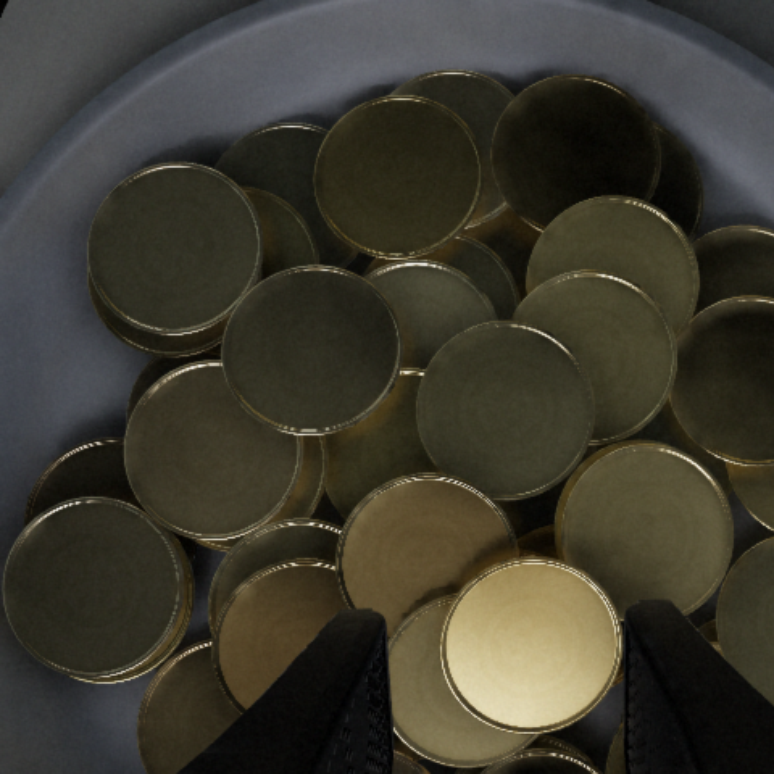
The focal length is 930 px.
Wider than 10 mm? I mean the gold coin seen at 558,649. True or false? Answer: True
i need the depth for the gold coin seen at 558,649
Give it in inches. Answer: 6.7 in
